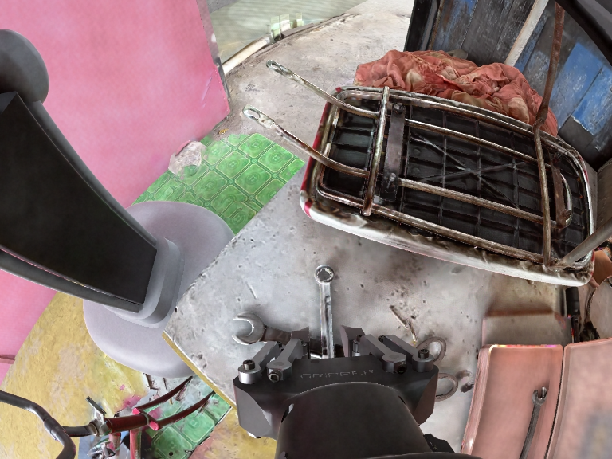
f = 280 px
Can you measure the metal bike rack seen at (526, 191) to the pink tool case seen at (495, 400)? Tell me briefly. About 21.5 cm, straight-line.
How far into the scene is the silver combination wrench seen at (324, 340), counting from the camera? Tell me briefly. 21.9 cm.
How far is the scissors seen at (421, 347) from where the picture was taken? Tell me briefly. Around 21.5 cm.
